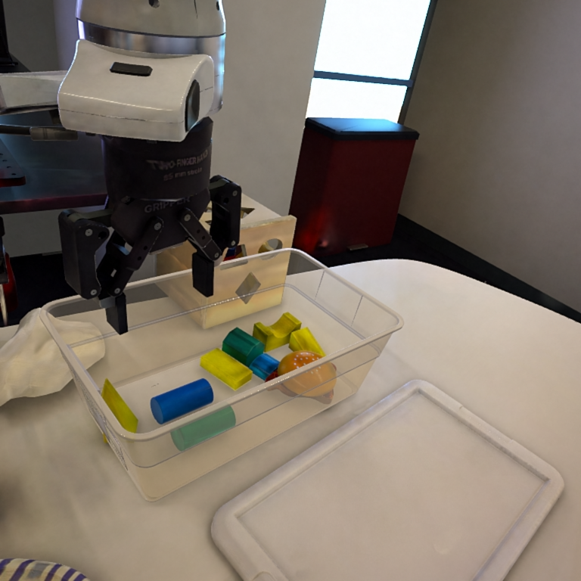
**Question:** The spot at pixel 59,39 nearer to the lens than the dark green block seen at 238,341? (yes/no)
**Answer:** No

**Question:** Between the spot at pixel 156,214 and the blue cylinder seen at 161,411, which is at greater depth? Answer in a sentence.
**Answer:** Of the spot at pixel 156,214 and the blue cylinder seen at 161,411, the one sitting further away is the blue cylinder seen at 161,411.

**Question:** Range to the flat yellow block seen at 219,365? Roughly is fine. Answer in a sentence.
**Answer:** The photo places the flat yellow block seen at 219,365 at a depth of 23 inches.

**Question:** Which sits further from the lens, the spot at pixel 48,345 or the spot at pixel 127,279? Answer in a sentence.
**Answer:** Looking at the spot at pixel 127,279 and the spot at pixel 48,345, the one further back is the spot at pixel 48,345.

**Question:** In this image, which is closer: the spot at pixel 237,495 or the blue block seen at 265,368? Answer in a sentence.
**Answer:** Comparing the spot at pixel 237,495 and the blue block seen at 265,368, the smaller distance from the camera belongs to the spot at pixel 237,495.

